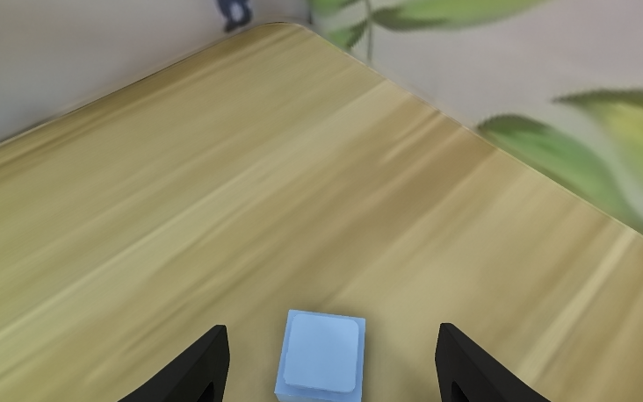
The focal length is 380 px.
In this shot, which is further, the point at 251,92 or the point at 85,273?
the point at 251,92

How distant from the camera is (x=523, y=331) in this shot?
17.1 cm

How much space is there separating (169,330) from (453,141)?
0.633 feet

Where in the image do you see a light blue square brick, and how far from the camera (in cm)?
[335,381], 13.7 cm

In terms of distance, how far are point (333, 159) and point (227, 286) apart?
98mm

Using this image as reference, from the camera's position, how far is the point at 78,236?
20.1cm

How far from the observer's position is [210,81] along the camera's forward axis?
0.913 ft

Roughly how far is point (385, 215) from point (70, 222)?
0.171 meters

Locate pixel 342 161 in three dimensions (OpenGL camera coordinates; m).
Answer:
(0.013, 0.024, -0.231)

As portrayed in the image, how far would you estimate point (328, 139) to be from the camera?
0.242 m

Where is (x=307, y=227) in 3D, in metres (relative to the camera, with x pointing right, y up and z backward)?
(-0.008, -0.014, -0.204)

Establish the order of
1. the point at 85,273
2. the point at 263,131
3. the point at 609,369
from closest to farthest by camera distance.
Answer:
the point at 609,369 → the point at 85,273 → the point at 263,131

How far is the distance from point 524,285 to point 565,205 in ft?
0.198

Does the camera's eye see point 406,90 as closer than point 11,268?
No

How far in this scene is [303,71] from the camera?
0.285 meters

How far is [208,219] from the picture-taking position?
20.7 centimetres

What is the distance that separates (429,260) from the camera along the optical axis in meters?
0.192

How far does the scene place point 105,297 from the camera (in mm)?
181
